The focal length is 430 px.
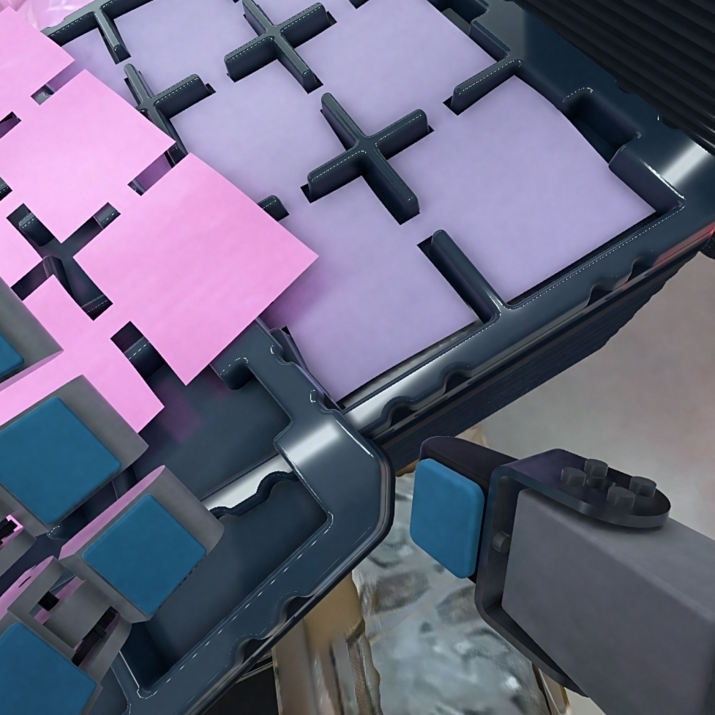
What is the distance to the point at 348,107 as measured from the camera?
22.5 cm

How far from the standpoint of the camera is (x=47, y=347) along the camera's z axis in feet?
0.319

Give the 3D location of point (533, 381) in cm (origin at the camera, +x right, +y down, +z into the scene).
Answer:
(10.6, 1.5, 25.8)

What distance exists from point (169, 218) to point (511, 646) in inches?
23.74

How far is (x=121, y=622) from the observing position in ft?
0.343

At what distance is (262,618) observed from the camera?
0.447ft

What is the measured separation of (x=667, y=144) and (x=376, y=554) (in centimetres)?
55.2

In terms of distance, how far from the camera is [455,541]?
0.090 m

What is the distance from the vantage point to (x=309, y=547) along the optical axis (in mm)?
141

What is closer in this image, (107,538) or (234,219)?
(107,538)

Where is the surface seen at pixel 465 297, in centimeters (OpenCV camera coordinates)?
(4.6, -2.6, 18.2)

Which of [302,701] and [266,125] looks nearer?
[266,125]

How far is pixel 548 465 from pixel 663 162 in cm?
16.1

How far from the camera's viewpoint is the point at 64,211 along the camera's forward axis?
209 mm

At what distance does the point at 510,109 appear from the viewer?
0.206m

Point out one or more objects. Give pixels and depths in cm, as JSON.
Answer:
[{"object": "black trays", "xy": [713, 78], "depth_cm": 22.5}]

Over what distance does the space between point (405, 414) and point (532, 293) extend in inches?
2.94

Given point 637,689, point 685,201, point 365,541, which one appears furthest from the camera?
point 685,201
